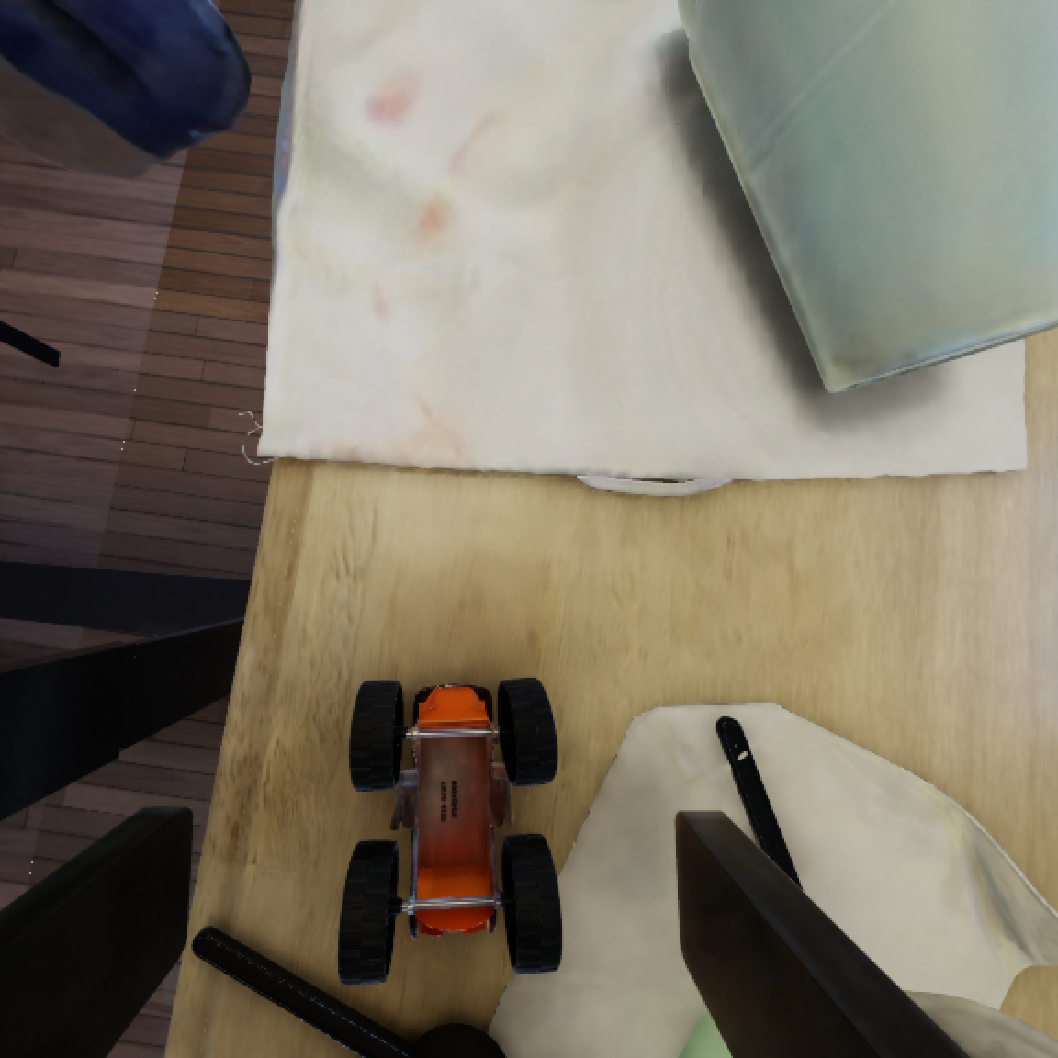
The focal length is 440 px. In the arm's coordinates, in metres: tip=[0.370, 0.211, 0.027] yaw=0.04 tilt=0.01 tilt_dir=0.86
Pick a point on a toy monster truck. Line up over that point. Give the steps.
Toy monster truck: at (449, 766)
Where the gripper would land: (449, 736)
Error right in the image ≈ -0.002 m
Error up in the image ≈ -0.015 m
Image right, in the arm's axes = (cos(yaw), sin(yaw)) = (cos(0.04), sin(0.04)) = (0.999, 0.040)
Image up, in the arm's axes = (-sin(yaw), cos(yaw)) = (-0.040, 0.999)
Move = error right × image right + error up × image up = -0.002 × (0.999, 0.040) + (-0.015) × (-0.040, 0.999) = (-0.001, -0.015) m
Goal = tip + move = (0.370, 0.211) + (-0.001, -0.015) = (0.369, 0.196) m
Length of the move = √((-0.001)² + (-0.015)²) = 0.015 m
Lined up before the move (within 0.02 m)? 0.015 < 0.02, so yes
